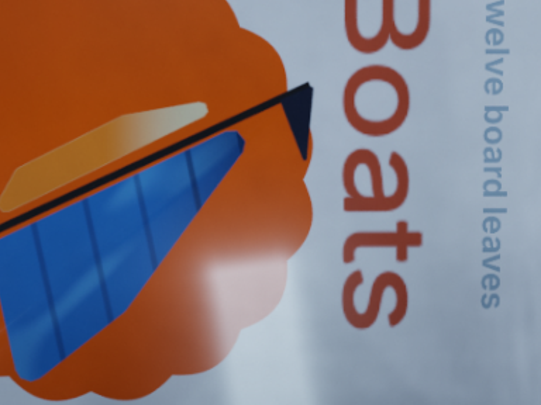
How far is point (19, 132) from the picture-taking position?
100 millimetres

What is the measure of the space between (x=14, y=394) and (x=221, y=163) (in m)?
0.041

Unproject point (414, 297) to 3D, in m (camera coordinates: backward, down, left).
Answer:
(-0.103, 0.013, -0.019)

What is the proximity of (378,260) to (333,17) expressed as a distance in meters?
0.033

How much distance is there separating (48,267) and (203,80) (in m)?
0.032

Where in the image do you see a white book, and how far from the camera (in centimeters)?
(148, 260), 10.2 centimeters

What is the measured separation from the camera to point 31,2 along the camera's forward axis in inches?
3.92

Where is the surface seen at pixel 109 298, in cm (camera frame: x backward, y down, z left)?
(-10.2, 1.3, 2.1)

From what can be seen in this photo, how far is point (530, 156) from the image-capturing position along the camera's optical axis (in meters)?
0.102

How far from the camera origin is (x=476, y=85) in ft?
0.334

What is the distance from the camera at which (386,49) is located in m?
0.101

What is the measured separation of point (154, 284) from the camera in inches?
4.00

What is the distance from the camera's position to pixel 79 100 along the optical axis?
0.100 meters

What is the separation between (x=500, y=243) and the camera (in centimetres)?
10.3

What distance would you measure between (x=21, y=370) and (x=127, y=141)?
0.034m
